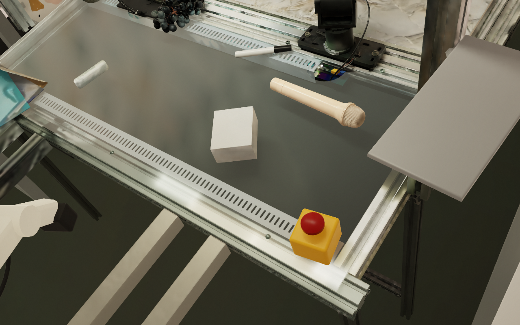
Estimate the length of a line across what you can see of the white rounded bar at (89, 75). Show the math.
True size ≈ 9.4 cm
Edges: (76, 85), (106, 63)
Size in the image = √((106 - 76)² + (85 - 63)²) = 37 px
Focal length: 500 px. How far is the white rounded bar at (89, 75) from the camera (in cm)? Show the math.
Depth = focal length · true size / size in the image = 500 · 9.4 / 37 = 127.0 cm
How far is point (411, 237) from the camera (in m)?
1.120
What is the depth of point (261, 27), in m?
1.283
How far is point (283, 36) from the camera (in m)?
1.232
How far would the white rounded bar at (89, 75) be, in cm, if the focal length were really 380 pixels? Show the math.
Depth = focal length · true size / size in the image = 380 · 9.4 / 37 = 96.5 cm
